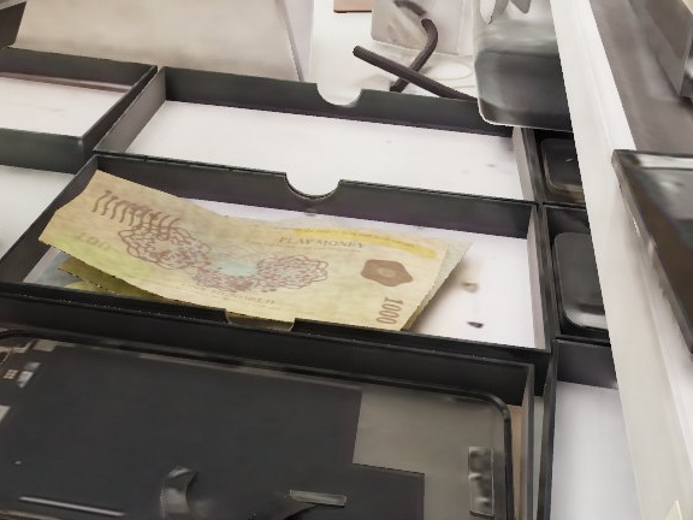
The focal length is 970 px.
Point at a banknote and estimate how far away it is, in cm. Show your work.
Location: (285, 271)
Edges: (51, 218), (426, 294)
Apparent size = sqrt((426 - 51)^2 + (294 - 218)^2) = 383 px
Actual size ≈ 12.8 cm
Depth = focal length * actual size / apparent size = 970 * 12.8 / 383 = 32.4 cm
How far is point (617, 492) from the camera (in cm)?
25.5
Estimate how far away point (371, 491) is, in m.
0.245
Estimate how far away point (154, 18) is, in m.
0.471
